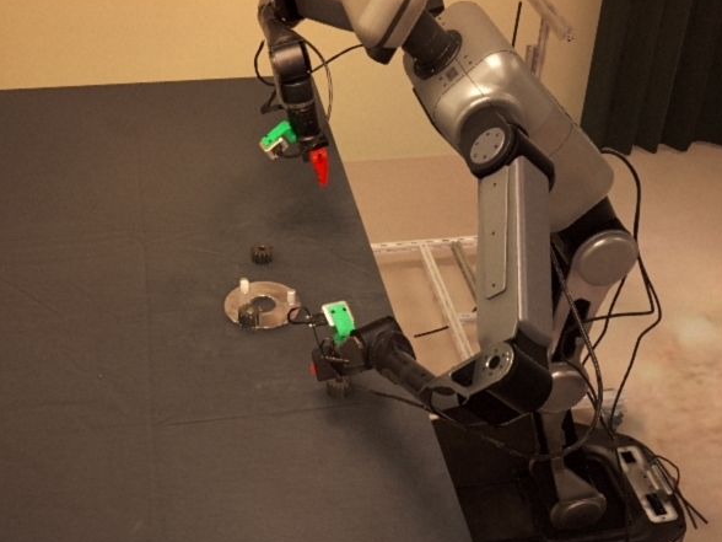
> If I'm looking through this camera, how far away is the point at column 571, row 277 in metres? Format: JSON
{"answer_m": 1.89}
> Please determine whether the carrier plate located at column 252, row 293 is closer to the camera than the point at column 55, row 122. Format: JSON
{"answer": true}
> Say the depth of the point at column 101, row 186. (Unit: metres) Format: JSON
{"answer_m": 2.26}
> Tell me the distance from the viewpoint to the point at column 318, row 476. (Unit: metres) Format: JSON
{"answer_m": 1.62}
